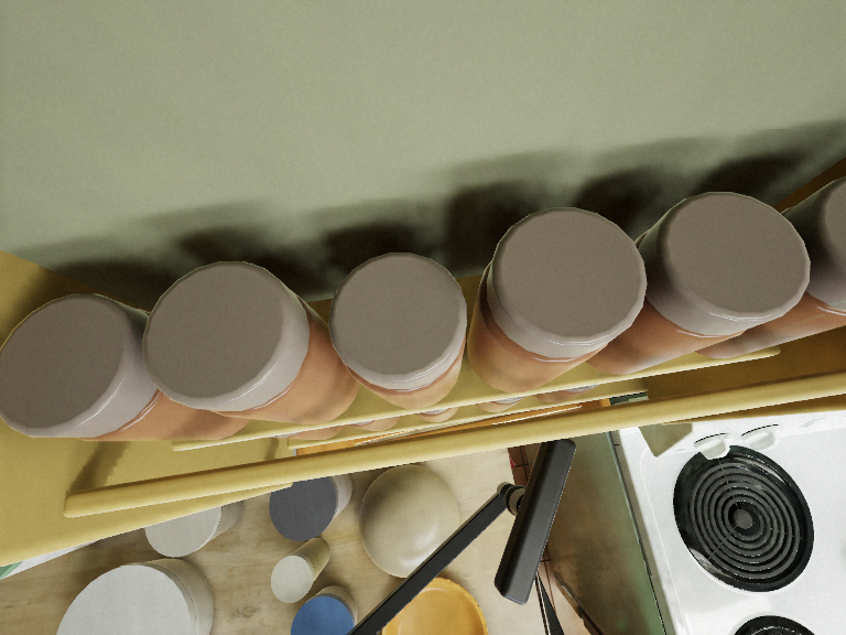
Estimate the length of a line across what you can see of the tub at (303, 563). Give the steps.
True size ≈ 6.0 cm
Edges: (283, 557), (315, 578)
Size in pixels = √((315 - 283)² + (578 - 557)²) = 38 px
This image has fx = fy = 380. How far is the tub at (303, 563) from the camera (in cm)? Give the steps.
Distance from the camera = focal length · true size / size in pixels = 380 · 6.0 / 38 = 60.0 cm
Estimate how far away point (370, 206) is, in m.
0.128
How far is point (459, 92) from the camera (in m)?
0.090
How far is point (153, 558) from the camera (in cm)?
72.9
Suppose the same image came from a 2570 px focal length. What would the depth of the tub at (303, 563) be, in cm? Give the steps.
Distance from the camera = focal length · true size / size in pixels = 2570 · 6.0 / 38 = 405.8 cm
